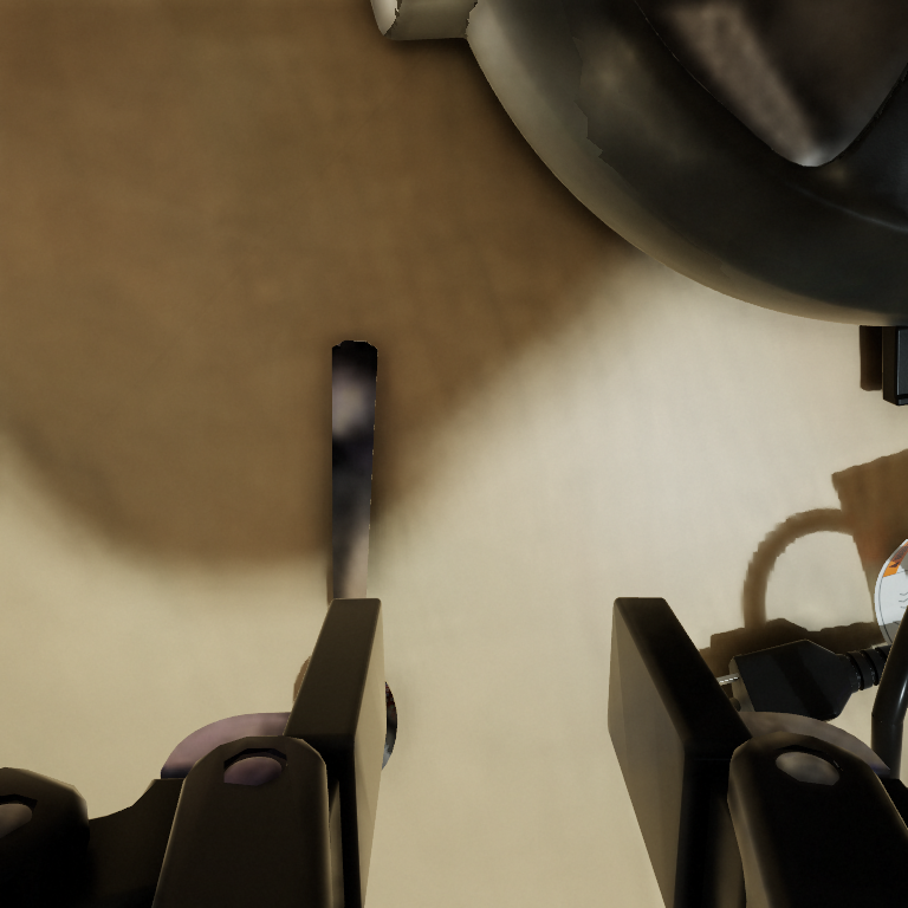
Taken left-right from the claw, point (897, 105) is located 8.9 cm to the right.
The alignment correction needed for the spoon at (345, 454) in the gripper's own frame is 3.8 cm to the left and 0.7 cm up.
Centering the claw on point (744, 700) means moving it 8.3 cm to the right and 6.9 cm down.
Moving straight along its axis, the tool tip reaches the level of the spoon at (345, 454) after 11.7 cm.
From the fingertips, the distance to point (402, 86) comes to 16.3 cm.
